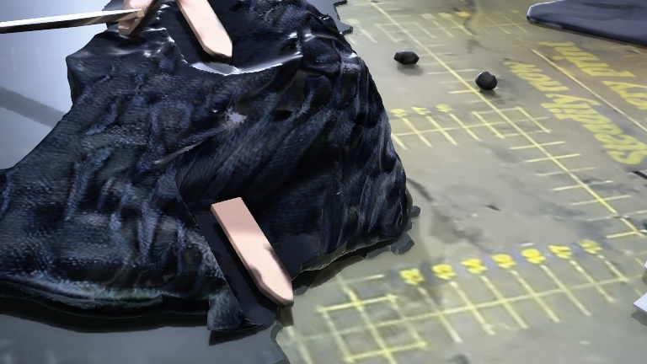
Would the point at x=337, y=115 be more than 15 cm from the camera in this shot? True or false?
True
Let me know the depth of the point at x=22, y=120. Use cm. Use a full sentence.
The point at x=22, y=120 lies at roughly 31.7 cm from the camera.
how far away is the wooden stick at x=275, y=274 from the camera in this shot
Use cm. Use a full sentence.
Looking through the camera, the wooden stick at x=275, y=274 is about 22.9 cm away.
